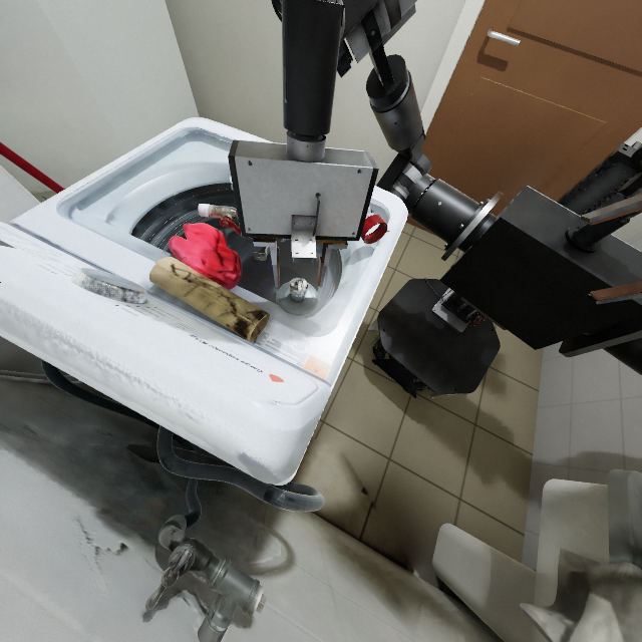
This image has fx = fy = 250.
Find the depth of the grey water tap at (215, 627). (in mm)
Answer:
about 269 millimetres
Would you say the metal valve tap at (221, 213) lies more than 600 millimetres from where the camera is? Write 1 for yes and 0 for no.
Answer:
0
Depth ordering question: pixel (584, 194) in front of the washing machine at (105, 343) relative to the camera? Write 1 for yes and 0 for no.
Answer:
0
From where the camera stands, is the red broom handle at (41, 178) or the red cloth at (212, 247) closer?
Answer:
the red cloth
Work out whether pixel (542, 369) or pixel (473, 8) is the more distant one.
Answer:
pixel (542, 369)
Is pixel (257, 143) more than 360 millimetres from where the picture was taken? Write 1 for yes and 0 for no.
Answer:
0
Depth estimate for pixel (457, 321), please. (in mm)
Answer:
about 1163 millimetres
